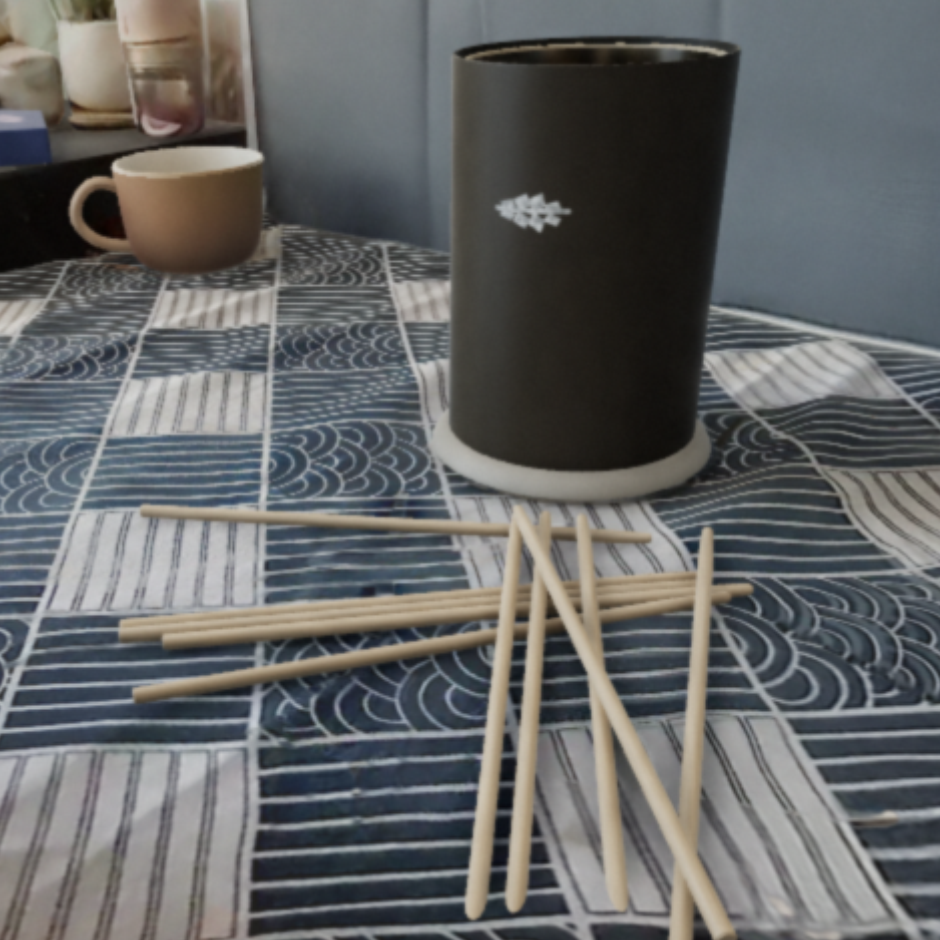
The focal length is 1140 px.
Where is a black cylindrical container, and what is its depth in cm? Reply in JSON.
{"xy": [598, 203], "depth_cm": 41.1}
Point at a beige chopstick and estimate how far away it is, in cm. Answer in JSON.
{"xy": [702, 606], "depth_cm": 37.0}
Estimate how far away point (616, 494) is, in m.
0.46
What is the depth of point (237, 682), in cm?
35.1
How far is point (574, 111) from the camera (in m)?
0.40
